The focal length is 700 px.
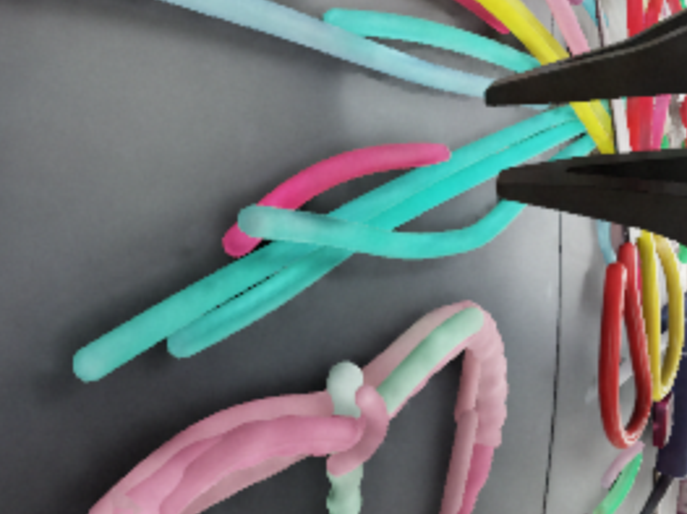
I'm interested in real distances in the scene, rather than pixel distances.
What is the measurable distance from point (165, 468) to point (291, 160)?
0.071 metres

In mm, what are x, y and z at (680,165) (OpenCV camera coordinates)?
(75, -22, 144)

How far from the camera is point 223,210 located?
0.138 metres

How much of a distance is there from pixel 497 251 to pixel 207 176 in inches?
4.63

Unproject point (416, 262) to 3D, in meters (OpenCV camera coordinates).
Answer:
(0.020, 0.001, 0.189)

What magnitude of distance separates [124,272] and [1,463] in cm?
4.0

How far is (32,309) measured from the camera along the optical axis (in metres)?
0.107

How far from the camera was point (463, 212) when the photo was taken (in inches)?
8.10

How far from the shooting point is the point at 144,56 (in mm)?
122

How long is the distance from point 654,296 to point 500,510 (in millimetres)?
135

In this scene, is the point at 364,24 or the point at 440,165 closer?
the point at 364,24

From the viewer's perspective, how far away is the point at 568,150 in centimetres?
25.3

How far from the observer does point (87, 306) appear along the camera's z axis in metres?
0.115

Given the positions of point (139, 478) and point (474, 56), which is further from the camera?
point (474, 56)

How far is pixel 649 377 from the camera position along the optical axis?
315 millimetres

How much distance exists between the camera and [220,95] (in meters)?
0.136

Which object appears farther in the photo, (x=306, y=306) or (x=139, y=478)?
(x=306, y=306)
